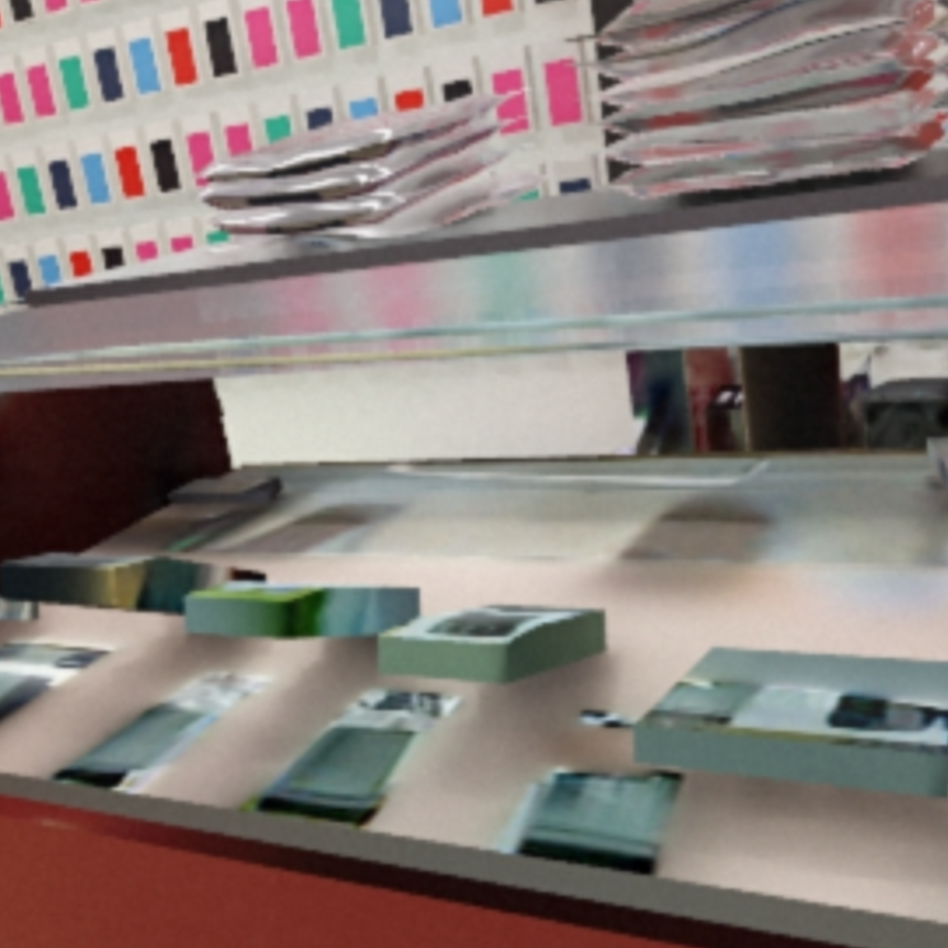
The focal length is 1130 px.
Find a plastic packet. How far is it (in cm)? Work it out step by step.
Location: (299, 159)
Endpoints: (192, 176), (492, 110)
Size in pixels = sqrt((492 - 192)^2 + (176 - 110)^2) = 307 px
Actual size: about 23.7 cm
Depth = focal length * actual size / size in pixels = 1130 * 23.7 / 307 = 87.2 cm
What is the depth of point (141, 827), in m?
0.52
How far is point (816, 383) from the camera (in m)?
1.48
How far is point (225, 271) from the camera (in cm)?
77.8
